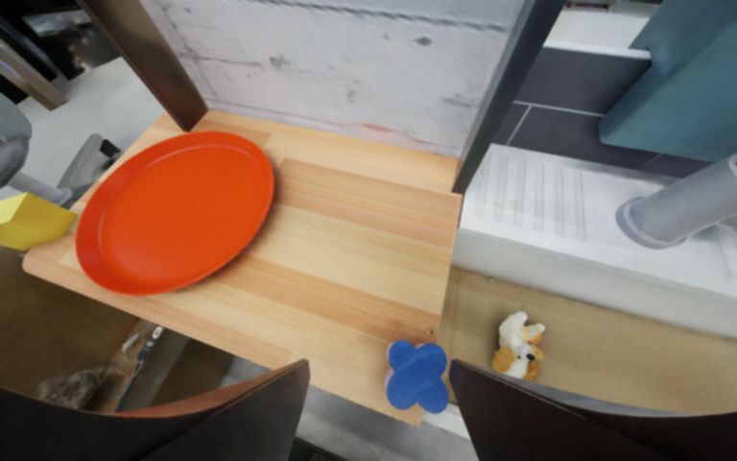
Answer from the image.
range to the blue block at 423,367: 145mm
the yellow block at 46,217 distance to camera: 229mm
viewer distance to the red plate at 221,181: 258mm
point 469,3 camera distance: 155mm
